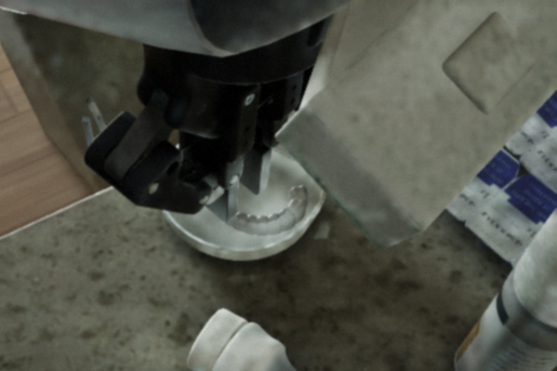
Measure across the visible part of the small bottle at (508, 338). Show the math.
True size ≈ 3.3 cm
Edge pixels: (480, 319), (552, 368)
Size in the image = √((552 − 480)² + (368 − 319)²) = 87 px
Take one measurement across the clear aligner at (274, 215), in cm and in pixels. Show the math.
True size ≈ 3.8 cm
Edge pixels: (239, 230), (308, 201)
Size in the image = √((308 − 239)² + (230 − 201)²) = 75 px
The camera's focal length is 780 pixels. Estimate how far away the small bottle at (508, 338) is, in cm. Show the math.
Distance = focal length × true size ÷ size in the image = 780 × 3.3 ÷ 87 = 29.6 cm
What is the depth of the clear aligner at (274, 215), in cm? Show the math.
Distance = focal length × true size ÷ size in the image = 780 × 3.8 ÷ 75 = 39.5 cm
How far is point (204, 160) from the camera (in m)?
0.32
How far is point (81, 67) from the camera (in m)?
1.06
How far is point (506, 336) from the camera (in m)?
0.30
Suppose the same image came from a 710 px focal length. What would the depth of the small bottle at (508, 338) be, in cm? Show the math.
Distance = focal length × true size ÷ size in the image = 710 × 3.3 ÷ 87 = 26.9 cm
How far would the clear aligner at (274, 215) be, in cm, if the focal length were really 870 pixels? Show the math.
Distance = focal length × true size ÷ size in the image = 870 × 3.8 ÷ 75 = 44.1 cm
